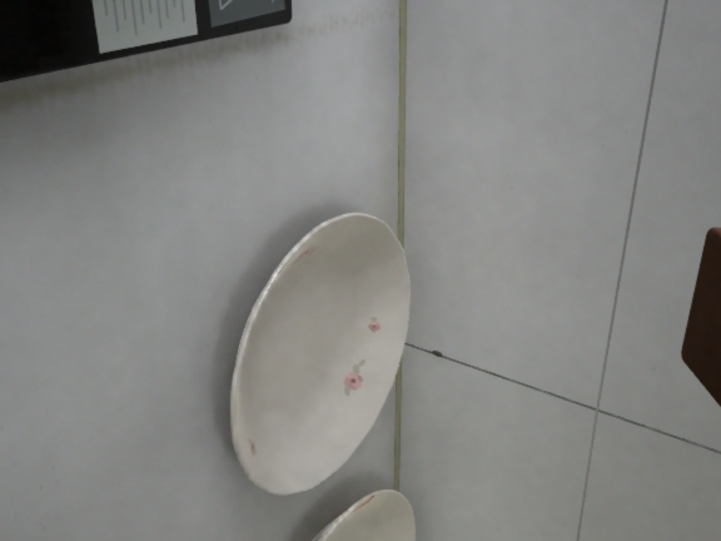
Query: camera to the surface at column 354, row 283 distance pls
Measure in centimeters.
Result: It's roughly 55.1 centimeters from the lens.
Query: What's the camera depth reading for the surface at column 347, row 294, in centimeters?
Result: Roughly 55.3 centimeters from the viewpoint.
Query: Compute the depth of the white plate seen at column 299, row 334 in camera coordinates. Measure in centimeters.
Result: Roughly 52.0 centimeters from the viewpoint.
